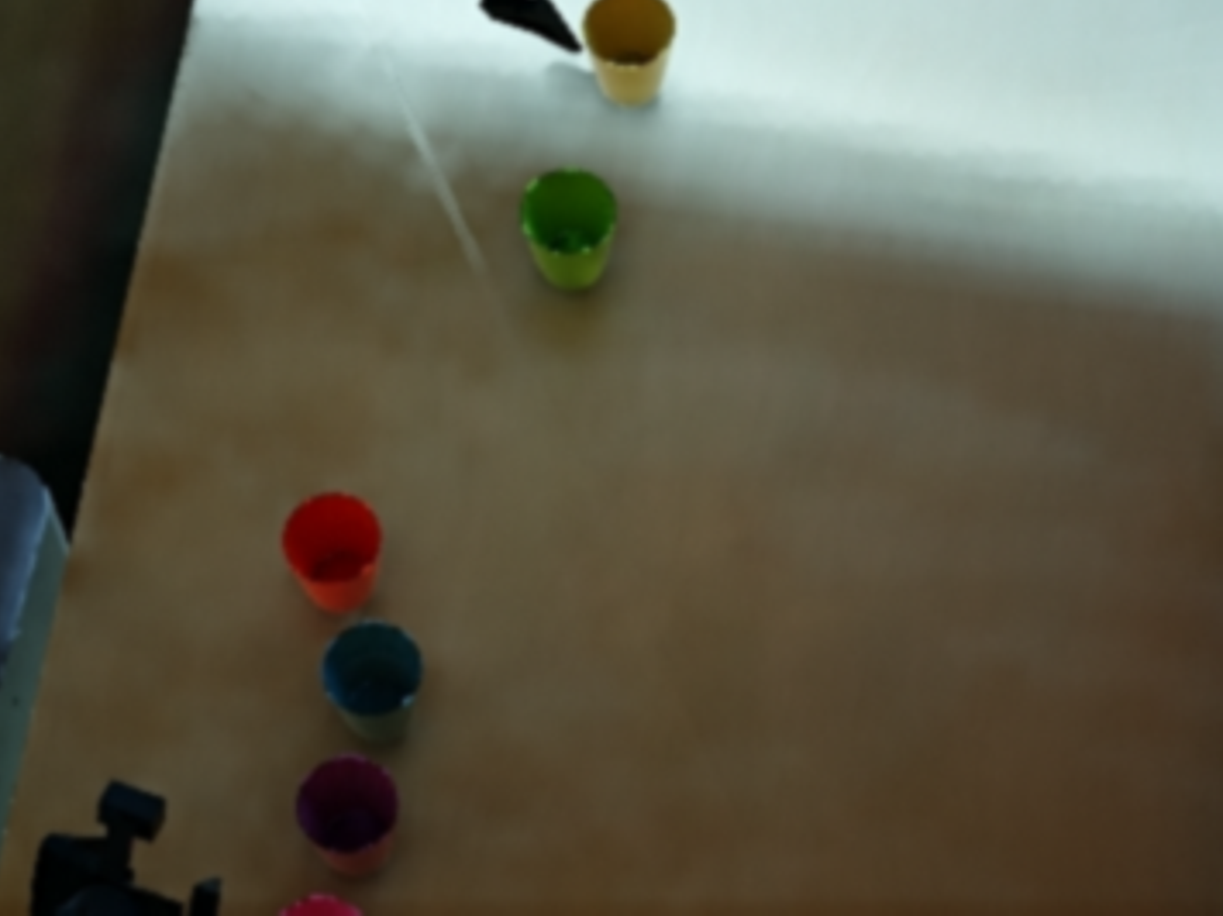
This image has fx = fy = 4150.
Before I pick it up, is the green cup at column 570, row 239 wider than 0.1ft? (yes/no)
yes
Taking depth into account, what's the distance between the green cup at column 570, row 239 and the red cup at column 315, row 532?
1.1ft
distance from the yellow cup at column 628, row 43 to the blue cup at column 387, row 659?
1.9ft
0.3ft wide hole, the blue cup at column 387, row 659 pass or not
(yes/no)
yes
